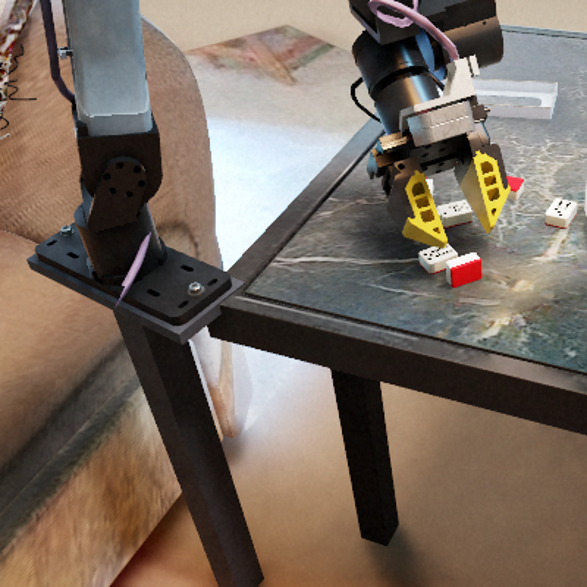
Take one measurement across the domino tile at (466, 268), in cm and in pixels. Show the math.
Real span ≈ 3.1 cm
Edge pixels: (446, 275), (481, 264)
Span in the image = sqrt((481 - 446)^2 + (275 - 264)^2) = 37 px
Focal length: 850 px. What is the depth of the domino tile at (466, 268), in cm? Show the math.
Distance from the camera = focal length * real span / span in the image = 850 * 3.1 / 37 = 71.2 cm
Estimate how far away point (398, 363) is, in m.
0.691
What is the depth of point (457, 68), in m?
0.652
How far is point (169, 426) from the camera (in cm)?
88.8
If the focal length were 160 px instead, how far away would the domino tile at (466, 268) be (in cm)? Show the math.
Distance from the camera = focal length * real span / span in the image = 160 * 3.1 / 37 = 13.4 cm
